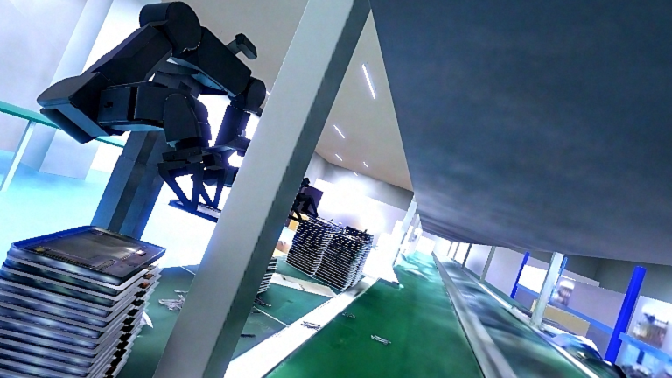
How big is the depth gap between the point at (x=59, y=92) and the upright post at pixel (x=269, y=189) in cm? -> 30.1 cm
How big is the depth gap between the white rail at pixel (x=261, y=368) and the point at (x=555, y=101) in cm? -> 8.7 cm
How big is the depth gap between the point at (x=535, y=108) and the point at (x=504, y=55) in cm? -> 8.0 cm
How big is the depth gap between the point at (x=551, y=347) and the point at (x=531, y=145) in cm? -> 100.4 cm
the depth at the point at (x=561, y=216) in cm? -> 98.4 cm
